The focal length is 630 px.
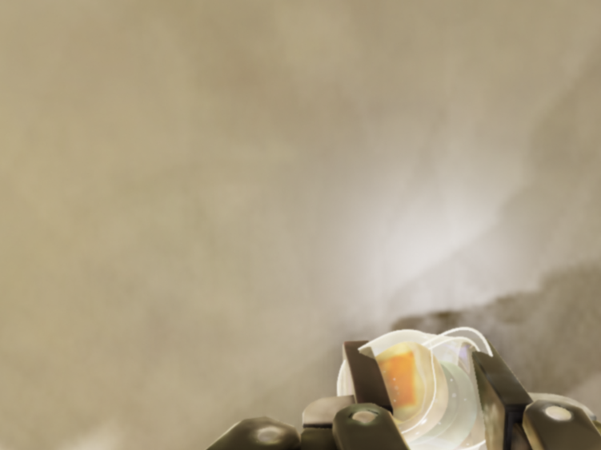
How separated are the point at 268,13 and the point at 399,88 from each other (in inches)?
1.51

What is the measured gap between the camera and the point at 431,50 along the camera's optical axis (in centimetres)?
16.3

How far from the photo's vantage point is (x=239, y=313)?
0.176 m

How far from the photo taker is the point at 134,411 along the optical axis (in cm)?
18.0

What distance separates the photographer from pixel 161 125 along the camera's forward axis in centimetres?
16.5

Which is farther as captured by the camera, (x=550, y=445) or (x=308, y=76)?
(x=308, y=76)

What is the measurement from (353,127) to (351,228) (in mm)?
27

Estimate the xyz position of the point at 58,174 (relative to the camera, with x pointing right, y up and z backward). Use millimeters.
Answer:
(-64, 13, -167)

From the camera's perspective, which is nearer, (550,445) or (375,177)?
(550,445)

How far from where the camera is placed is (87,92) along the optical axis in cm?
16.3

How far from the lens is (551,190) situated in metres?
0.171

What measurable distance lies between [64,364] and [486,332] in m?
0.120

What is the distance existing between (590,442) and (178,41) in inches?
5.03

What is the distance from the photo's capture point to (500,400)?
13.4cm

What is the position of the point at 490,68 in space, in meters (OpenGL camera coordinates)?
(0.048, 0.040, -0.165)

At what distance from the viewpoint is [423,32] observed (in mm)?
162

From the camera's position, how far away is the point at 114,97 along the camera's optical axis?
16.3 centimetres

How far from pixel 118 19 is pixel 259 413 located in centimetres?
11.4

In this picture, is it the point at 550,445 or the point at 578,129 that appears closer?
the point at 550,445

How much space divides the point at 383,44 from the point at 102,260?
3.69 inches

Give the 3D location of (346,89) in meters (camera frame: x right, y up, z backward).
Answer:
(0.012, 0.035, -0.165)
